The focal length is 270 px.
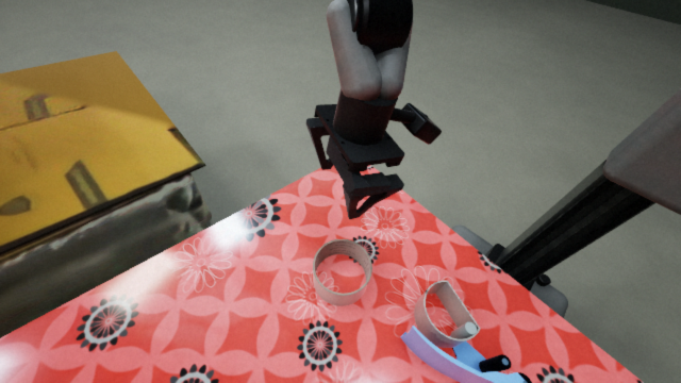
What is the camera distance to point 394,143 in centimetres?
29.2

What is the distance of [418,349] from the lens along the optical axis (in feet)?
1.096

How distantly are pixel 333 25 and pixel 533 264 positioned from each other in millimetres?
918

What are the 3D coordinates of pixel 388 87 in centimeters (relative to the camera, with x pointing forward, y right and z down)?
(24.7, 4.4, -9.5)

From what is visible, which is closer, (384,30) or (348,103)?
(384,30)

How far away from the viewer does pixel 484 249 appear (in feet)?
3.559

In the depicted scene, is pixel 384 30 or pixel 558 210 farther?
pixel 558 210

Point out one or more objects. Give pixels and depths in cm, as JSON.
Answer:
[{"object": "blue tape dispenser", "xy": [426, 351], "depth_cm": 32.2}]

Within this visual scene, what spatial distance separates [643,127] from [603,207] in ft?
0.772

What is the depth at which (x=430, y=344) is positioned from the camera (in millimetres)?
307

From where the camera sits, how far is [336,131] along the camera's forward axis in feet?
0.920

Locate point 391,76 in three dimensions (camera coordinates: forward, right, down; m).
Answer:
(0.244, 0.046, -0.104)

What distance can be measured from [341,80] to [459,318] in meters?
0.336

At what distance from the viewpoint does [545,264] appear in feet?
2.554

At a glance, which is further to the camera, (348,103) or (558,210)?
(558,210)

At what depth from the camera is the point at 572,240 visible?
0.703 metres

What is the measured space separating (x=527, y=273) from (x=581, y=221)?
0.277m

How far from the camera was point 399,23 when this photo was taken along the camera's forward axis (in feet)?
0.743
